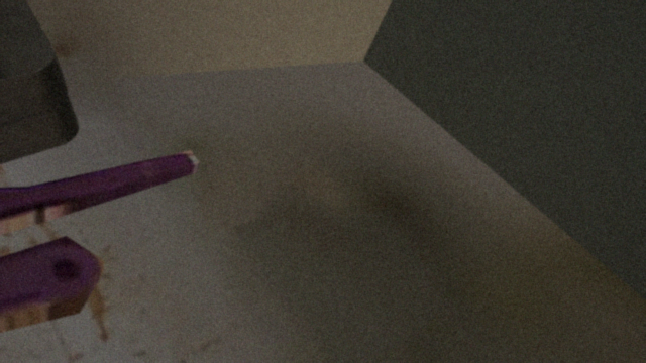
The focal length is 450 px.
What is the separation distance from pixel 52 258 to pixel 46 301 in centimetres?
2.0

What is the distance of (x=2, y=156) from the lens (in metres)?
0.103

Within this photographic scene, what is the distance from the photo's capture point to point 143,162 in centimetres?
29.6

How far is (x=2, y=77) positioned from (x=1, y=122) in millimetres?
12

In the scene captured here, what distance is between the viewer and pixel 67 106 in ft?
0.349

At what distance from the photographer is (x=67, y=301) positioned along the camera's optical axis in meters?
0.178

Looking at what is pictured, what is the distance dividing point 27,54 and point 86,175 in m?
0.195

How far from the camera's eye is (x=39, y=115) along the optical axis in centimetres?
10.1

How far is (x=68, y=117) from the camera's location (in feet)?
0.354

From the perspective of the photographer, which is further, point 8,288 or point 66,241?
point 66,241

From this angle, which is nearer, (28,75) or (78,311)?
(28,75)

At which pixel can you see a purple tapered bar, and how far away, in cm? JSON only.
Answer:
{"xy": [65, 272], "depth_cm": 18.6}

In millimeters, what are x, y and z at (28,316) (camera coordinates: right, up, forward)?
(-111, -51, 171)

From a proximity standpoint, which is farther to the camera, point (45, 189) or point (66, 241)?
point (45, 189)

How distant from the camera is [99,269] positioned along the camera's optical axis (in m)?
0.193

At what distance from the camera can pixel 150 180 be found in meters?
0.291

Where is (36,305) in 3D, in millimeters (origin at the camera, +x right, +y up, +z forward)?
(-109, -47, 173)
